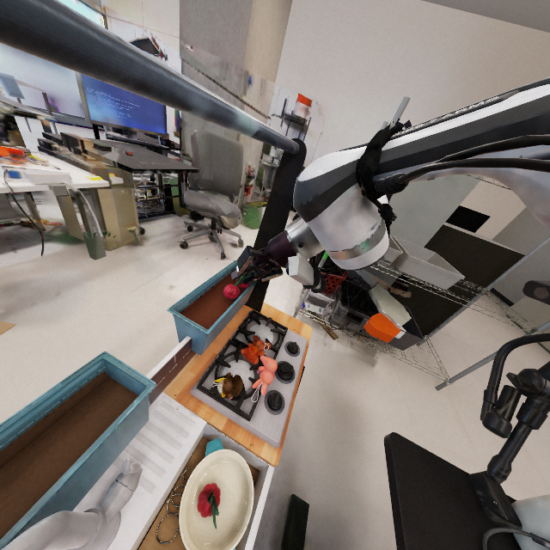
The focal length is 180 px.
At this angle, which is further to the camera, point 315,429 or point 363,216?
point 315,429

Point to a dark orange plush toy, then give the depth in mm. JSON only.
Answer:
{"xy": [253, 358], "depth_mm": 457}

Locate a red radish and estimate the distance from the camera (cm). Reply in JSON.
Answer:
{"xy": [211, 490], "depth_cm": 33.7}

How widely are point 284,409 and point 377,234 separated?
426 millimetres

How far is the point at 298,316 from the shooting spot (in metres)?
1.525

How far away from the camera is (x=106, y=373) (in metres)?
0.284

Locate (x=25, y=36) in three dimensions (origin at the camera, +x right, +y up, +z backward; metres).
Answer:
(-0.092, 0.088, -0.067)

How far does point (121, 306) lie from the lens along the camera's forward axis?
1.136m

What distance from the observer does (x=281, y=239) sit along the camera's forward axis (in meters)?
0.383

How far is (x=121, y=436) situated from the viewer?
253 mm

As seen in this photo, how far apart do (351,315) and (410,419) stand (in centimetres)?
68.0

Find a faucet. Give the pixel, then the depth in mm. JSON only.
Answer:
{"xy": [118, 491], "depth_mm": 243}

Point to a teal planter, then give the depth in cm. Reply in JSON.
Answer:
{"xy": [211, 302], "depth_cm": 45.6}

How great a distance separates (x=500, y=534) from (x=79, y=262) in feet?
6.825

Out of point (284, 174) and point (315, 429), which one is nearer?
point (284, 174)

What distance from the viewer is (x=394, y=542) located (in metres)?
0.695

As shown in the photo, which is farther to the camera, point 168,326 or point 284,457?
point 168,326

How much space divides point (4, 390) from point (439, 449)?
6.795 feet

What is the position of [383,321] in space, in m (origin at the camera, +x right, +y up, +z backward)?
(0.704, -0.303, -1.173)

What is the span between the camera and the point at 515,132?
0.124m

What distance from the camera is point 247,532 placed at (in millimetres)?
299
